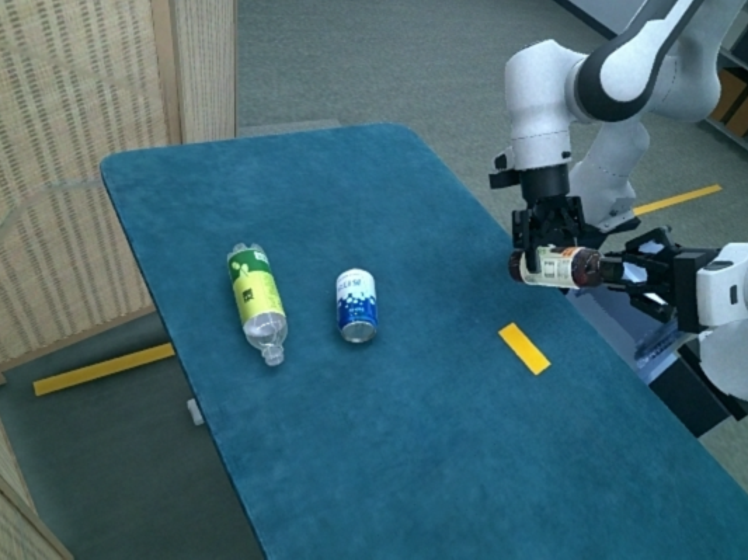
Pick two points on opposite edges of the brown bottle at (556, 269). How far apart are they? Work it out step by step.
Real size: about 6.1 cm
Endpoints: (555, 286), (559, 247)
Size in pixels = sqrt((559 - 555)^2 + (286 - 247)^2) = 39 px
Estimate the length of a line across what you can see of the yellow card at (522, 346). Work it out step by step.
Real size: about 10.3 cm
Endpoints: (505, 327), (542, 369)
Size in pixels = sqrt((542 - 505)^2 + (369 - 327)^2) = 56 px
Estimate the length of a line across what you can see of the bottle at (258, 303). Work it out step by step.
Real size: about 6.0 cm
Endpoints: (238, 309), (278, 299)
Size in pixels = sqrt((278 - 238)^2 + (309 - 299)^2) = 41 px
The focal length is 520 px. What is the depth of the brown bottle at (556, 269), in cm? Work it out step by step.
Depth = focal length * real size / size in pixels = 520 * 6.1 / 39 = 81.3 cm
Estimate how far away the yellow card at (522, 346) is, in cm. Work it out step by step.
Depth = focal length * real size / size in pixels = 520 * 10.3 / 56 = 95.6 cm
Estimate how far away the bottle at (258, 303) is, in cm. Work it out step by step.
Depth = focal length * real size / size in pixels = 520 * 6.0 / 41 = 76.1 cm
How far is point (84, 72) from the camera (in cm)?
98.8
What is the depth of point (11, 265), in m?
1.154
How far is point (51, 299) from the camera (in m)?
1.287
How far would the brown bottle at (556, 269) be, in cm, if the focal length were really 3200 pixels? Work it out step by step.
Depth = focal length * real size / size in pixels = 3200 * 6.1 / 39 = 500.5 cm
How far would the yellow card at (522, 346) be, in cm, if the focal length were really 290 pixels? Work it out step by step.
Depth = focal length * real size / size in pixels = 290 * 10.3 / 56 = 53.3 cm
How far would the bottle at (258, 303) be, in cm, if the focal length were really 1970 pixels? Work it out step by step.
Depth = focal length * real size / size in pixels = 1970 * 6.0 / 41 = 288.3 cm
